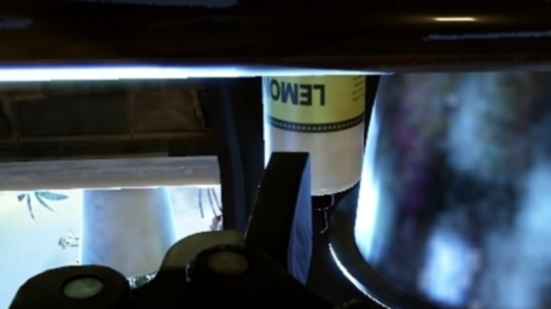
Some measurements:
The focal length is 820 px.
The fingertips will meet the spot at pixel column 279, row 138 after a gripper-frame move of 85 mm left, 118 mm down and 291 mm forward.
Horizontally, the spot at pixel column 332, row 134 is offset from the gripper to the left.
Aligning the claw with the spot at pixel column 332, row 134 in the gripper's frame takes 54 mm left and 115 mm down.
